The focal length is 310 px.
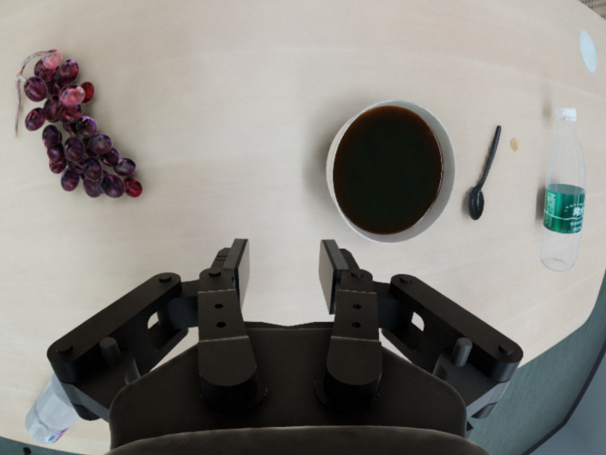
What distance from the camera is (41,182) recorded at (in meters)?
0.220

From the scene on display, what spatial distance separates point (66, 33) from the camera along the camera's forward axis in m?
0.186

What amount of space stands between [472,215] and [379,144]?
16.5 cm

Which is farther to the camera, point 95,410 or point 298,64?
point 298,64

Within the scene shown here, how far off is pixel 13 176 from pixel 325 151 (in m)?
0.316

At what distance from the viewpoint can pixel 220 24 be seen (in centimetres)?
22.0

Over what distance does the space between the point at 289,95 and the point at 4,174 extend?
0.301m

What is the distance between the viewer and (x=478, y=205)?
1.063 feet

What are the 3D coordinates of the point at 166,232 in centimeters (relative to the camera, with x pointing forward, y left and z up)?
(26.3, 12.4, -0.5)

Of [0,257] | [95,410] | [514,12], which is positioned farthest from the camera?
[514,12]

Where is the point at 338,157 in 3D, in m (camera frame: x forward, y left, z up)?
(0.233, -0.028, 0.054)

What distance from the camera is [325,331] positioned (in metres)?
0.085

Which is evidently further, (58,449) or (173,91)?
(58,449)

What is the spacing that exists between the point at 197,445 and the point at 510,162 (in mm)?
419

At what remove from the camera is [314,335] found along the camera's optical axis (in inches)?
3.27

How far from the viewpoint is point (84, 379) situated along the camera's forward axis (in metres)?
0.062

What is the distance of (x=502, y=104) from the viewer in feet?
0.989
